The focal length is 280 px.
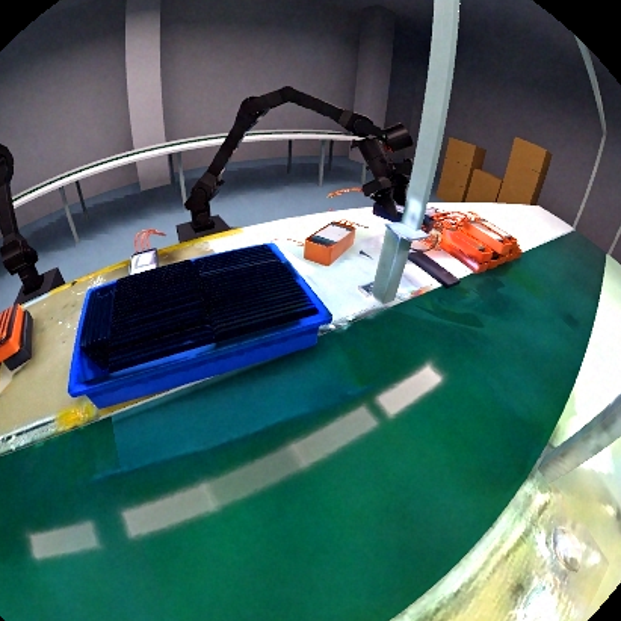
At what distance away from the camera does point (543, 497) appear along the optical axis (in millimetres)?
239

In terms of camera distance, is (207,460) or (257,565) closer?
(257,565)

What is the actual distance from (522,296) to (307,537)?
765 millimetres

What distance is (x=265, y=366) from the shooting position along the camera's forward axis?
1.312 ft

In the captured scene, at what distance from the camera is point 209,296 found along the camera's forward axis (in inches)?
15.71

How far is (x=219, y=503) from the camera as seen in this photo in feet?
0.803

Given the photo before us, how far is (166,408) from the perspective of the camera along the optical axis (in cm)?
32.8

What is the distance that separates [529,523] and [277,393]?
0.409m

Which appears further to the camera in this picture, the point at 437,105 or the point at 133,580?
the point at 437,105

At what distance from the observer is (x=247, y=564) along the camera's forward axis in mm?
196

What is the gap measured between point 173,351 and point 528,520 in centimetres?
52.4

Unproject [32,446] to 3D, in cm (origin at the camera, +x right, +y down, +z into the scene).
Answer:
(-41.0, 19.0, 23.2)

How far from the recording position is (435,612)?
14.9 centimetres

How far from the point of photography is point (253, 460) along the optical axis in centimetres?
29.1

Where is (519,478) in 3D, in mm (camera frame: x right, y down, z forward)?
(301, 227, 271)

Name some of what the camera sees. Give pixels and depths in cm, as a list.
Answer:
- grey metal post (446, 67): 26.5 cm
- orange black power bank (11, 333): 30.0 cm
- blue tray (284, 343): 39.7 cm

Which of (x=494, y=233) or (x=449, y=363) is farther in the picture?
(x=494, y=233)

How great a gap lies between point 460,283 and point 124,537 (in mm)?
792
